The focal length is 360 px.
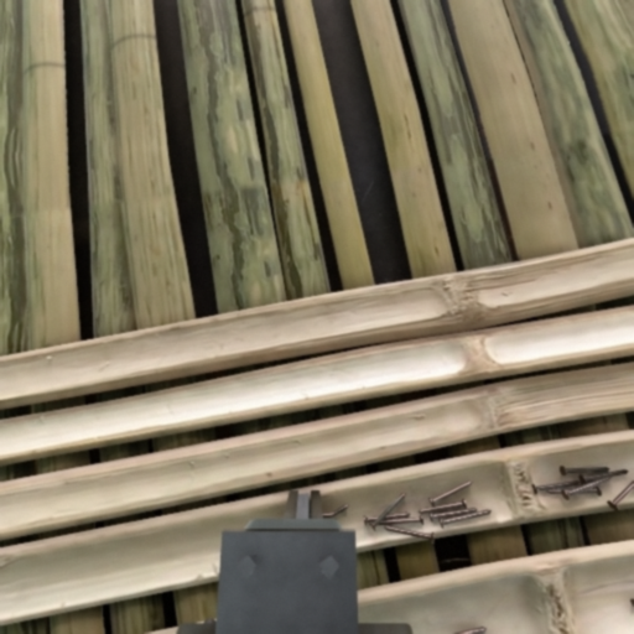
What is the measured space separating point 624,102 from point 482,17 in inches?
3.88

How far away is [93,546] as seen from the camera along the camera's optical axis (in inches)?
6.60

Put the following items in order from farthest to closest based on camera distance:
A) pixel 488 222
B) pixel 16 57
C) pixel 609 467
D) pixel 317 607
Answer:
pixel 16 57, pixel 488 222, pixel 609 467, pixel 317 607

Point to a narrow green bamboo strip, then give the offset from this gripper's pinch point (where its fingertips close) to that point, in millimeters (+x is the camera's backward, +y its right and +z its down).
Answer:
(347,224), offset (-39, 23, -140)

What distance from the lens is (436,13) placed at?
0.758 ft

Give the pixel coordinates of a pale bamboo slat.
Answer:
(369, 494)

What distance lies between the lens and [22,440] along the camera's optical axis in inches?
7.09

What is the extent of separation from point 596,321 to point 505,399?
2.38 inches

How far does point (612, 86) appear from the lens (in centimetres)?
21.2

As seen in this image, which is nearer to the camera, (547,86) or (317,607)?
(317,607)

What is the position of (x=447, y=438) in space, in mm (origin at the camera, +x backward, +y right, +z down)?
(-169, 62, 58)

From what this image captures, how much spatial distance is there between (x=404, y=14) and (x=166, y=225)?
0.675ft

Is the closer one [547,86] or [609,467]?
[609,467]

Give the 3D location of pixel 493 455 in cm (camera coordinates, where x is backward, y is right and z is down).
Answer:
(-16.6, 8.1, 6.4)

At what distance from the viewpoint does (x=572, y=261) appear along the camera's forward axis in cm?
18.0

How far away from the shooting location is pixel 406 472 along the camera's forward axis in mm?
167

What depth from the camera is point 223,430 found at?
8.01 inches

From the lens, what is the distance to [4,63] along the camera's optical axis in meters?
0.238

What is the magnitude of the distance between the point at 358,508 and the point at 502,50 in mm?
272
